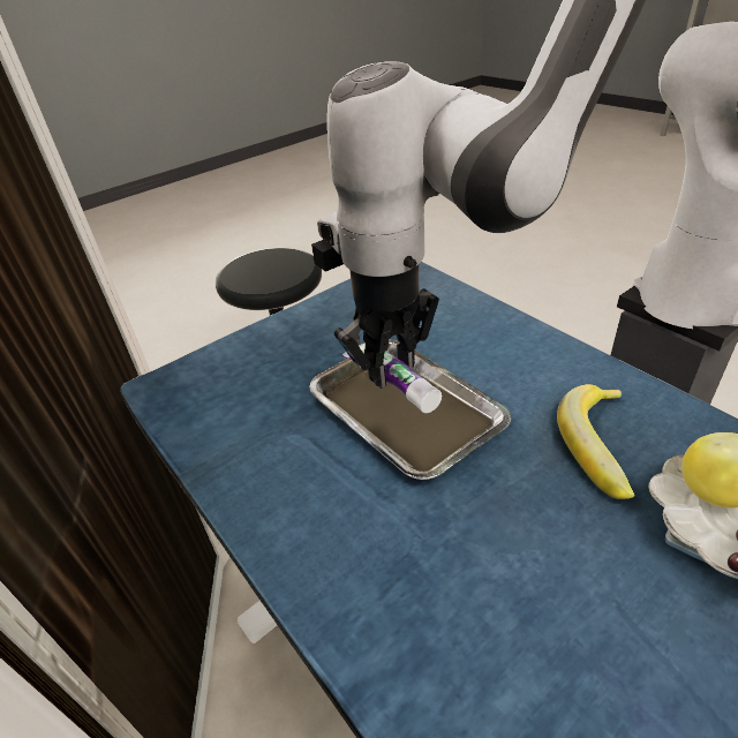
Operator: Guess how far the yellow banana located at 574,420 is from the lens. Tell me briefly.
Robot: Approximately 26.9 in.
Operator: does the stool located at 258,291 sit further than 90 in away from the lens
Return a boolean.
Robot: false
Operator: What's the distance between the yellow banana located at 574,420 and the stool located at 258,291? Answer in a sentence.
Robot: The distance is about 44.0 in.
Operator: Could you check if the surface at 414,210 is closer to the camera than 40 in? Return a boolean.
Robot: true
Operator: Depth reading at the surface at 489,398? Tell me briefly.
Robot: 29.7 in.
Operator: How far away from the viewer does the surface at 412,99 sit? Tell me briefly.
Robot: Looks like 18.4 in.
Operator: What's the distance to the surface at 90,600 from the camera position? Answer in a sentence.
Robot: I'd estimate 29.8 in.
Operator: Give the depth of the surface at 95,338 relative to the camera. Answer in a sentence.
Robot: Its depth is about 34.0 in.
